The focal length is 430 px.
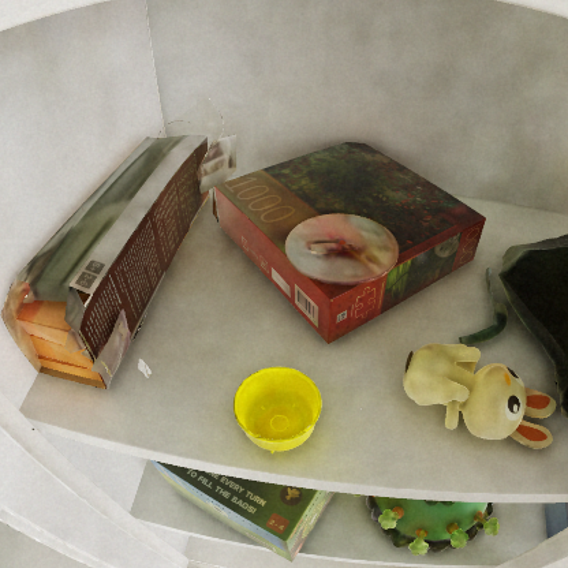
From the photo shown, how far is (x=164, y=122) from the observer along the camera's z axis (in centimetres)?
54.3

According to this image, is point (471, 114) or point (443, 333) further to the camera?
point (471, 114)

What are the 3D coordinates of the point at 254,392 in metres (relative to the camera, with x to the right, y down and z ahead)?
(-0.022, 0.078, 0.305)

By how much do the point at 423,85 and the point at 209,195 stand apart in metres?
0.29

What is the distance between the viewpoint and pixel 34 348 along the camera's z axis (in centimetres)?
33.2

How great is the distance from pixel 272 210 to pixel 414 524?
40.3cm

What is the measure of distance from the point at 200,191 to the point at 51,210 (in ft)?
0.62

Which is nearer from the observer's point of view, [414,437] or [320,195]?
[414,437]

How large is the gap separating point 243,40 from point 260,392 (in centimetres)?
39.3

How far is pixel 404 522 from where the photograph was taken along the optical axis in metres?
0.46

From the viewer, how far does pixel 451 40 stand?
40.3cm

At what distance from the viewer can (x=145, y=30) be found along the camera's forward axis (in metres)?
0.45

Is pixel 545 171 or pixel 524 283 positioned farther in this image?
pixel 545 171

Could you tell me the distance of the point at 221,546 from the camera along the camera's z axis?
28.67 inches

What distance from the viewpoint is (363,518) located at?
0.50 metres

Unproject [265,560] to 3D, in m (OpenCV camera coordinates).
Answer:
(-0.043, 0.524, 0.706)

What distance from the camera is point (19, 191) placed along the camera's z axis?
0.31 metres
